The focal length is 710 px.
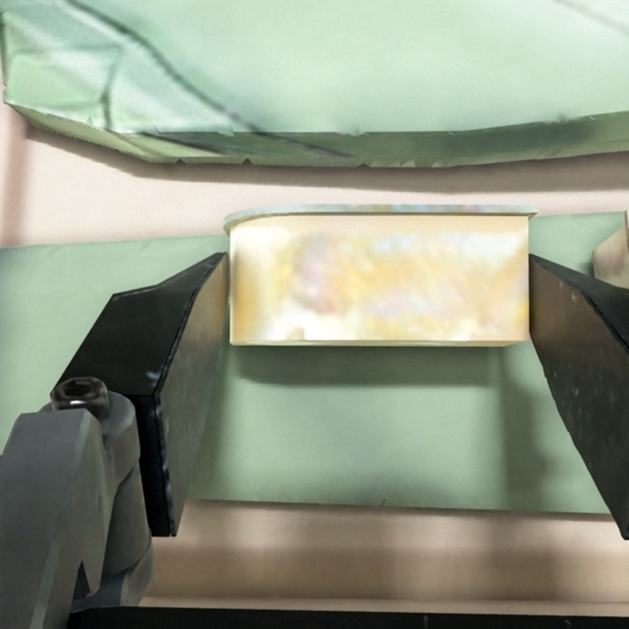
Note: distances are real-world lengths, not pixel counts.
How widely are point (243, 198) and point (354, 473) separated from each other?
0.239ft

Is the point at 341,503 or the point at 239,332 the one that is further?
the point at 341,503

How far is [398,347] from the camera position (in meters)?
0.152

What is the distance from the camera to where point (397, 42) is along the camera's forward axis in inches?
6.06

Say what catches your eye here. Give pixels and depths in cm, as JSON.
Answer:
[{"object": "cream block", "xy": [414, 271], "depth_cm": 12.4}]

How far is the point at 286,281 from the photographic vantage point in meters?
0.124

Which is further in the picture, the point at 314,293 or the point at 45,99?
the point at 45,99

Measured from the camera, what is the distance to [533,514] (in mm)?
163

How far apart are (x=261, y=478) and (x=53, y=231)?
82 mm

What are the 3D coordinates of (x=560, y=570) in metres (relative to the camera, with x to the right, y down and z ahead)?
(0.056, 0.058, 0.161)

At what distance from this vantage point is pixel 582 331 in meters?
0.099

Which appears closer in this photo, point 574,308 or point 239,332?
point 574,308

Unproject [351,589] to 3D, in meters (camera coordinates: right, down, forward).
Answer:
(0.008, 0.062, 0.161)

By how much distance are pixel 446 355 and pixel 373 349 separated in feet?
0.051

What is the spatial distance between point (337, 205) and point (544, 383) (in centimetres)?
6.2

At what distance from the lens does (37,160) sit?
181 millimetres

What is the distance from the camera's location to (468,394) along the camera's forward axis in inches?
5.91

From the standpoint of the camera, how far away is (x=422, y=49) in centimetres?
15.3
